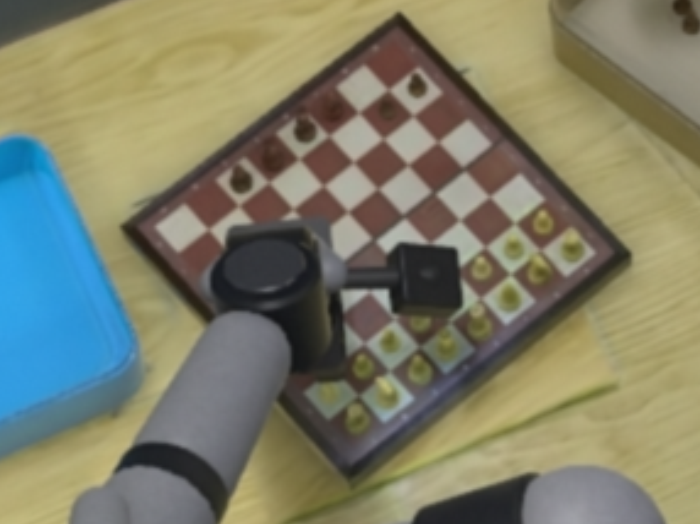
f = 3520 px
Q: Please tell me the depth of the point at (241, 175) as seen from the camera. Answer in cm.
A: 230 centimeters
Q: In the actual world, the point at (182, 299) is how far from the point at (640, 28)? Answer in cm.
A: 36 centimeters
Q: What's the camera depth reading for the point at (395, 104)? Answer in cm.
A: 233 centimeters
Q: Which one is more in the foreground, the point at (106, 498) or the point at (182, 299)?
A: The point at (106, 498)
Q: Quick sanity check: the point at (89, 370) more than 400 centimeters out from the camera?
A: No
